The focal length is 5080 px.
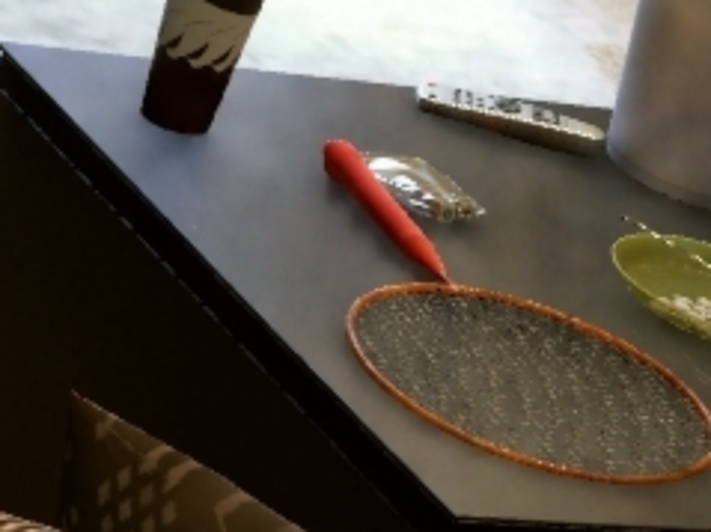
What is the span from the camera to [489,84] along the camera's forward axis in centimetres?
574.6

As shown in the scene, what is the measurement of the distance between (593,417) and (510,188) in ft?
1.478

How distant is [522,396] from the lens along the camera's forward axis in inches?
150.51

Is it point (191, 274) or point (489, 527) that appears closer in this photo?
point (489, 527)

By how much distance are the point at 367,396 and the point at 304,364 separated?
0.186 ft

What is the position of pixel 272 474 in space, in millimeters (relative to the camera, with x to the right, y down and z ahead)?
(-62, 155, 3786)

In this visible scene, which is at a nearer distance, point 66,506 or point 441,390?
point 66,506

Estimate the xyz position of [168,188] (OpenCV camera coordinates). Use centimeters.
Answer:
(-14.7, -6.1, 399.0)

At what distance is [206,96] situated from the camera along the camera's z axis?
410.3cm

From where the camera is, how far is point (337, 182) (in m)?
4.114

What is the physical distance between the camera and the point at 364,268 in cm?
396.4

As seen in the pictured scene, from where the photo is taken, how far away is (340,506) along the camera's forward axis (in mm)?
3705

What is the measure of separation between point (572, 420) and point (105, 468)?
1.003 m

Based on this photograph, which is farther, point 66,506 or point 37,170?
point 37,170

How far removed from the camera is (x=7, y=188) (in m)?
4.152

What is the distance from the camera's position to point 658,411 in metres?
3.883

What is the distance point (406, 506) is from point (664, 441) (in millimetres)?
281
